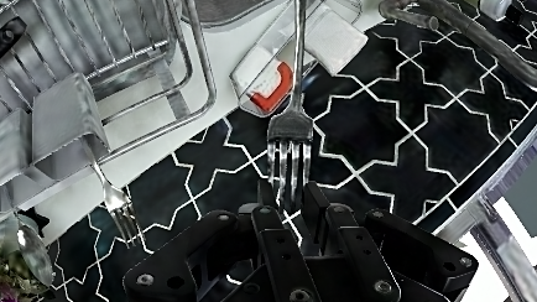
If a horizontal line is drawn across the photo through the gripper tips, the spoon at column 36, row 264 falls below it.
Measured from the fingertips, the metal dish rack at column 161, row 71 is 22.0 centimetres away.
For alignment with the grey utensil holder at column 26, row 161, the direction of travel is left.
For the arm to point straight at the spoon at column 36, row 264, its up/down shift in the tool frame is 10.9 centimetres down.
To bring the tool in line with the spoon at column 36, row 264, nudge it left.
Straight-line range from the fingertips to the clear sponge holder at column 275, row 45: 25.0 centimetres.
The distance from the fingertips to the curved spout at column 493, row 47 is 38.0 centimetres.
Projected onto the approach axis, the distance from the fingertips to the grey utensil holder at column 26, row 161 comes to 6.5 centimetres.
